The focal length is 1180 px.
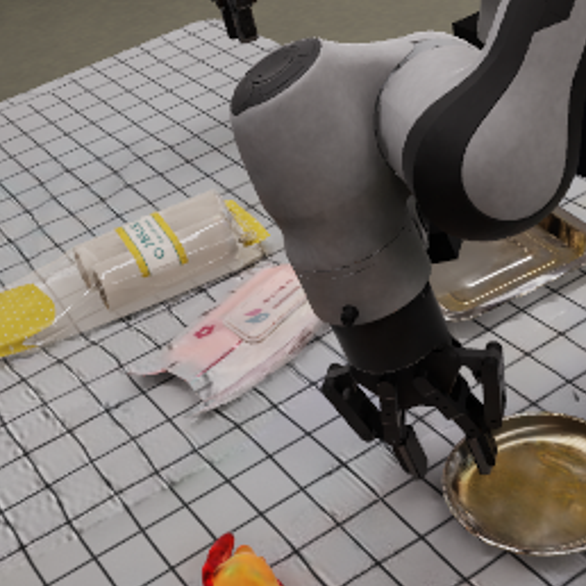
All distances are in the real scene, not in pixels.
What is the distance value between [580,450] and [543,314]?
169mm

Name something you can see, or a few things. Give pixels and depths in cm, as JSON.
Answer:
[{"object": "silver round plate", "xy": [537, 491], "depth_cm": 89.8}]

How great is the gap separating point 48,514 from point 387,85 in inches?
17.97

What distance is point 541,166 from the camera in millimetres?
662

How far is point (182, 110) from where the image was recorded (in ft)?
4.928

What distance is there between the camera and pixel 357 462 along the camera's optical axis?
0.953m

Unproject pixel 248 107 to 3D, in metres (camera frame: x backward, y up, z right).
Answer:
(-0.721, 0.115, -0.027)

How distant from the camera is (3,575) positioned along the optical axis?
91.9 centimetres

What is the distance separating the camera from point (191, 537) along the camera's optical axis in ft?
3.016

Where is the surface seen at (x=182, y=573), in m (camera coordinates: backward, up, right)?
(-0.893, -0.202, -0.081)

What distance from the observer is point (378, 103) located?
0.745 metres

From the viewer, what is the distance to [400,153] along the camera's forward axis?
70.3cm

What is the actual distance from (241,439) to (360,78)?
14.77 inches

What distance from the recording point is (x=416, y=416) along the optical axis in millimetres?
982

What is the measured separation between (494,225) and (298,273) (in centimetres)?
15.9
